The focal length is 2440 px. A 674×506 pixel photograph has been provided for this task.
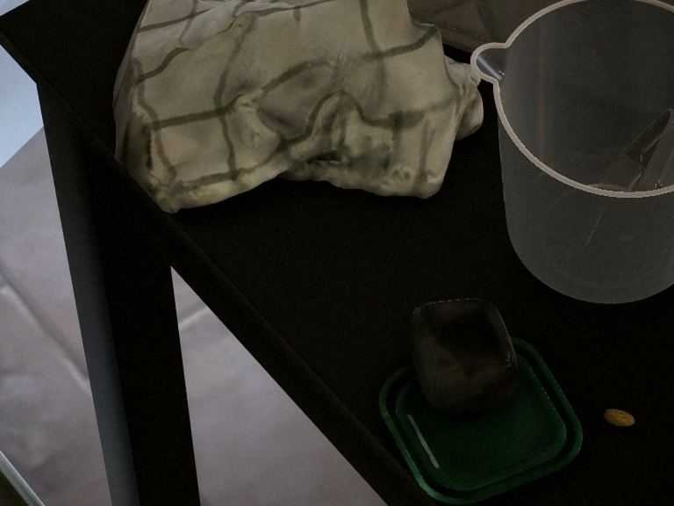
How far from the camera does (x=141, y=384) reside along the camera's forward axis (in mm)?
1686

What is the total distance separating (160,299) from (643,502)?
1.622 ft

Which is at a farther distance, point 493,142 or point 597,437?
point 493,142

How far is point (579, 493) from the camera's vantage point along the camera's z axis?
1236mm

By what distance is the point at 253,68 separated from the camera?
52.88 inches

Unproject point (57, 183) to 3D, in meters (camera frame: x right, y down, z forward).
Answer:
(-0.178, -0.044, 1.552)

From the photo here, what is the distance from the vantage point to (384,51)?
132.1cm

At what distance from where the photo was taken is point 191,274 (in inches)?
56.01

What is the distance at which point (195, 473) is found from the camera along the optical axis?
1816mm

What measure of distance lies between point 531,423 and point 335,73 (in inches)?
8.86

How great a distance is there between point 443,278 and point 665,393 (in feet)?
0.451

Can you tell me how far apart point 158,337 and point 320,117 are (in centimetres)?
36.6

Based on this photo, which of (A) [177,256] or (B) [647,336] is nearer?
(B) [647,336]

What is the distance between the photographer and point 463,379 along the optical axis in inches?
48.31

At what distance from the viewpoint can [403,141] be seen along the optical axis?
4.385 ft

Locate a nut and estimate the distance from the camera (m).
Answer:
(612,415), 1.258 m

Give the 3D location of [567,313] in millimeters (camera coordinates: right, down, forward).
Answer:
(123, 32, 1304)

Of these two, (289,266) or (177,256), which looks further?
(177,256)
